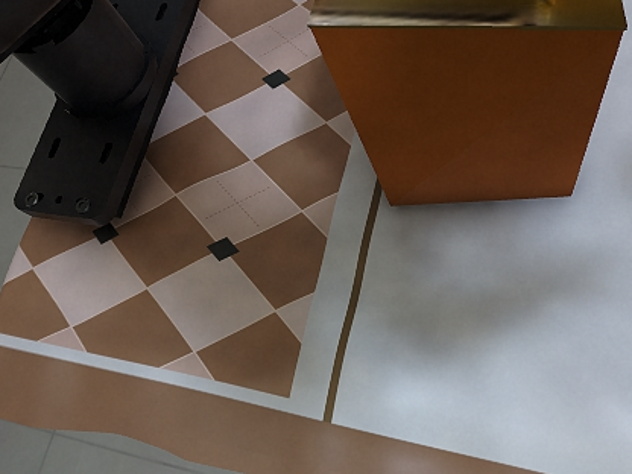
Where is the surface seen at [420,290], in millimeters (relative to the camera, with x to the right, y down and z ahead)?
(54, 28, 269)

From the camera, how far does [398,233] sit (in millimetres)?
287

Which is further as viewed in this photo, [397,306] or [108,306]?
[108,306]

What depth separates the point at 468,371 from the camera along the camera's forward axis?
242mm

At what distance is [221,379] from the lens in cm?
28.0

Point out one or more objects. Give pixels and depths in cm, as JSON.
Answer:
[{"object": "orange gold box", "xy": [473, 8], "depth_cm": 18.2}]

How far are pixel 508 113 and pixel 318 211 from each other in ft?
0.41

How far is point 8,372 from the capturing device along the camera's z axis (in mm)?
317

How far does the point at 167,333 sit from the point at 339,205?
0.12 metres

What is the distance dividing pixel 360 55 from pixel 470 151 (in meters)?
0.07

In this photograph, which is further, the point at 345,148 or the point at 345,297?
the point at 345,148

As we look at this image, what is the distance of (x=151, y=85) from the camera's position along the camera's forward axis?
350mm

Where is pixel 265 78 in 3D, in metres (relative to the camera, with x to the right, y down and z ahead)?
(-0.033, -0.104, 0.357)

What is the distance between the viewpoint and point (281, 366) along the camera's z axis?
274mm

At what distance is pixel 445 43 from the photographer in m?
0.19

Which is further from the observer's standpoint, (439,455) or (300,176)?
(300,176)

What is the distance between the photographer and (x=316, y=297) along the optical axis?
11.20 inches

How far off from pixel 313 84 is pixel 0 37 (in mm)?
168
